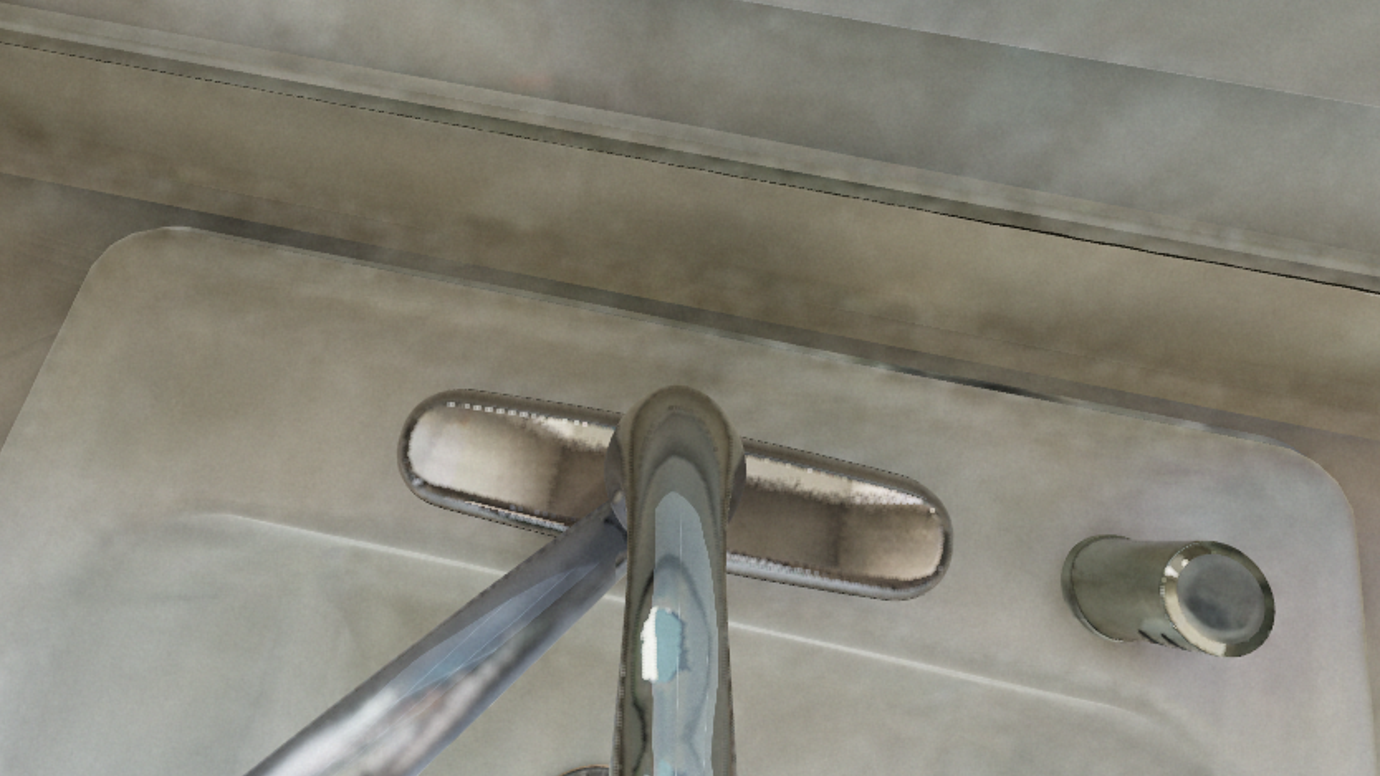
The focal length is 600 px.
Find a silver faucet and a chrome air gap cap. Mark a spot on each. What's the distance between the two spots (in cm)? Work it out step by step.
Silver faucet: pixel (854, 507), depth: about 26.2 cm
Chrome air gap cap: pixel (1188, 586), depth: about 21.8 cm
Difference in the image plane: about 10.9 cm
Depth difference = 26.2 - 21.8 = 4.4 cm
Distance = sqrt(difference in the image plane^2 + depth difference^2) = sqrt(10.9^2 + 4.4^2) = 11.8 cm
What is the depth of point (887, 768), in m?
0.426
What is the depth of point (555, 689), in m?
0.439
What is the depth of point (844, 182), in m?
0.231
